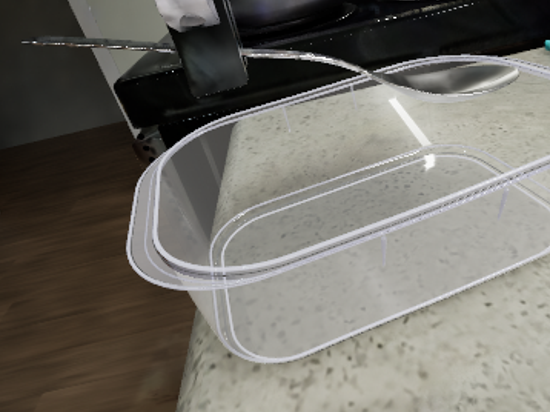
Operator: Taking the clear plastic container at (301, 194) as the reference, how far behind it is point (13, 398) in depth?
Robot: Around 111.6 centimetres deeper.
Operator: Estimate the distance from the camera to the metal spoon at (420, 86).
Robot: Maybe 17.7 centimetres.
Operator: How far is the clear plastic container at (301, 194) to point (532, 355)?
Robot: They're about 14.5 centimetres apart.
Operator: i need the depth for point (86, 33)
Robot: It's 183.0 centimetres away.
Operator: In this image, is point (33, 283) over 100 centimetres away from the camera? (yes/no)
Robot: yes
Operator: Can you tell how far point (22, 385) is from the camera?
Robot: Roughly 139.6 centimetres.
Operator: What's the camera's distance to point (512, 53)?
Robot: The depth is 35.4 centimetres.
